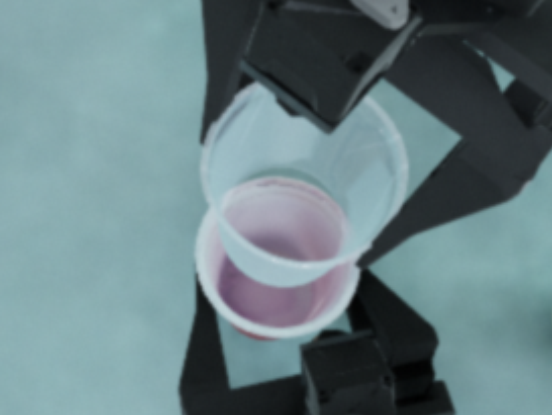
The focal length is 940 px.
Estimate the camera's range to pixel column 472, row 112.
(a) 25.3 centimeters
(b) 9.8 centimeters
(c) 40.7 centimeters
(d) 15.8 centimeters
a
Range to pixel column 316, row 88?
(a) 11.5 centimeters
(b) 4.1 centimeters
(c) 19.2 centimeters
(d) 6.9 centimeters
c
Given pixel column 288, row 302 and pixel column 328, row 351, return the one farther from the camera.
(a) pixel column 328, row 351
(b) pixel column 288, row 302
b
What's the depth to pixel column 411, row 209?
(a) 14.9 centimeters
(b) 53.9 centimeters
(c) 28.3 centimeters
c
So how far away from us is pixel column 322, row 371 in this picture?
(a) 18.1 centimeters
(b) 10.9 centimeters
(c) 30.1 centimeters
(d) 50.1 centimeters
c
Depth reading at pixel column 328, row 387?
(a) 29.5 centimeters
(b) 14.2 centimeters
a
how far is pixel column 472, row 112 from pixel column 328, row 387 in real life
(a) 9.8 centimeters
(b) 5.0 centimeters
a
